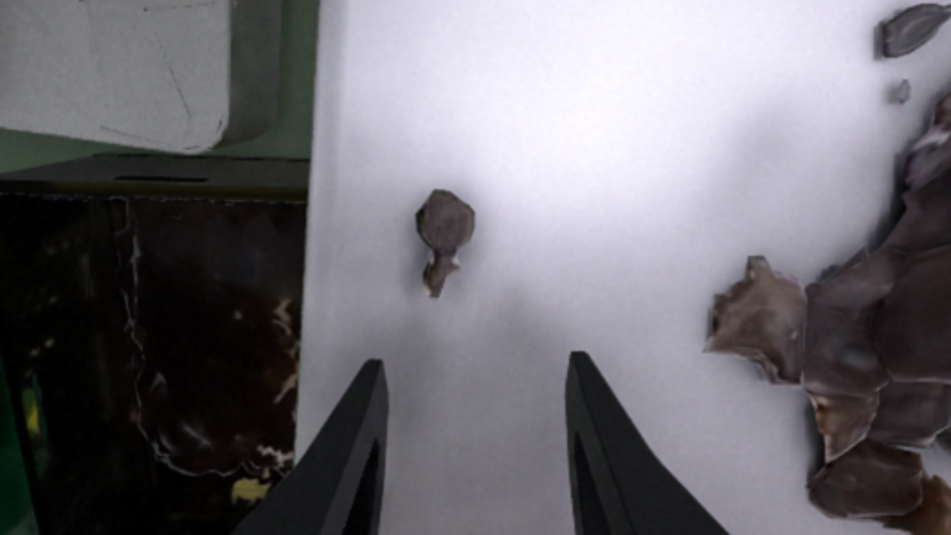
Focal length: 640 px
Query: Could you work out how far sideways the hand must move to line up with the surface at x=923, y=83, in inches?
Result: 4.5 in right to line up with the surface at x=923, y=83.
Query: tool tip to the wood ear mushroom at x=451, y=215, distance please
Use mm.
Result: About 52 mm.
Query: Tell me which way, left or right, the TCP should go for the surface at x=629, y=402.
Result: It's right for the surface at x=629, y=402.
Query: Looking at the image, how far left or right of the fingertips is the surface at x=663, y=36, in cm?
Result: Something like 4.7 cm right.
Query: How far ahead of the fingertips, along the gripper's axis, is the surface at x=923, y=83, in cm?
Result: Estimated 7.4 cm.
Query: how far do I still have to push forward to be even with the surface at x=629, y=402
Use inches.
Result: Roughly 1.2 in ahead of the tips.
